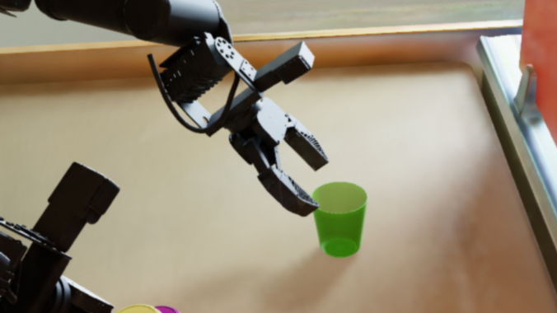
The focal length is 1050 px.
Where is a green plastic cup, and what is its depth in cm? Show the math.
Position in the image: (337, 229)
Endpoints: (339, 182), (339, 257)
Size in pixels = 257 - 182 = 75 px
Physical size ~ 10.4 cm
Depth = focal length * physical size / size in pixels = 1050 * 10.4 / 75 = 145.6 cm
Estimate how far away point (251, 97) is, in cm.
133.1
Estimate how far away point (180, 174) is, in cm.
164.4
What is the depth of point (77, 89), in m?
1.898
